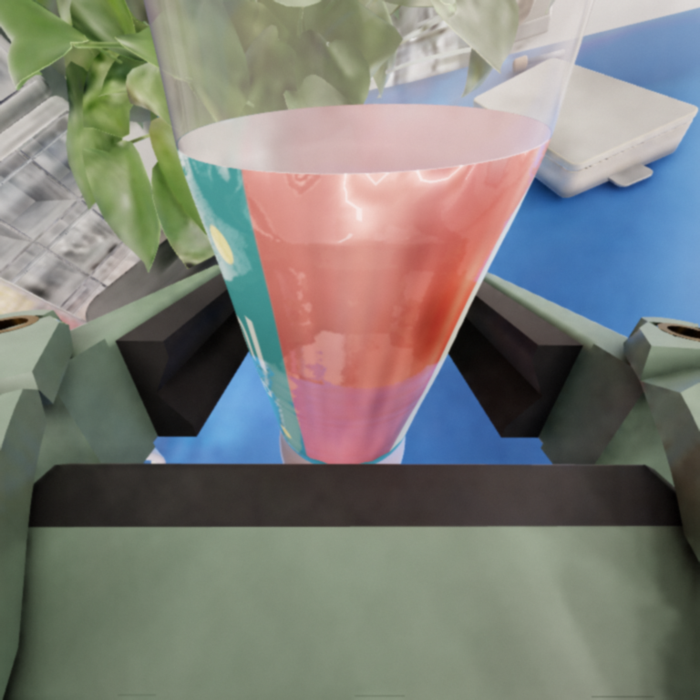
> lateral delta fingertips to the shallow rectangular container seen at (644, 153)
Right by 23.8 cm
> How much farther forward along the tool axis is the shallow rectangular container seen at (644, 153) than the fingertips?
17.3 cm
